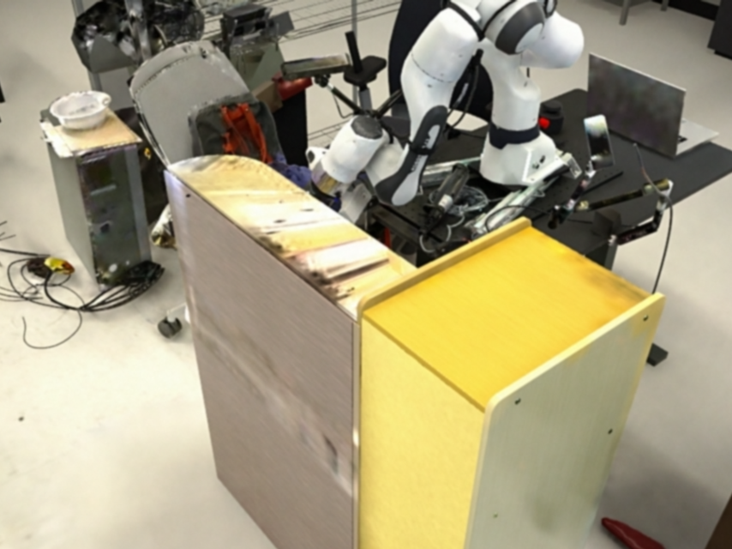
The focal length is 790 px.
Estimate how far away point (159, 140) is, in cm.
224.7
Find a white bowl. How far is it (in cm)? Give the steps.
Pixel: (87, 106)
Opposite edges: (51, 114), (108, 105)
Size in pixels = √((108 - 51)² + (114 - 105)²) = 58 px
True size ≈ 19.5 cm
Distance = focal length · true size / size in pixels = 790 · 19.5 / 58 = 265.6 cm
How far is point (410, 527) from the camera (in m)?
1.40
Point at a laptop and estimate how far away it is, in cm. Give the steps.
Pixel: (627, 104)
Opposite edges: (588, 82), (713, 139)
Size in pixels = √((713 - 588)² + (139 - 82)²) = 137 px
True size ≈ 38.9 cm
Distance = focal length · true size / size in pixels = 790 · 38.9 / 137 = 224.3 cm
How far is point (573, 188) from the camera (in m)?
2.05
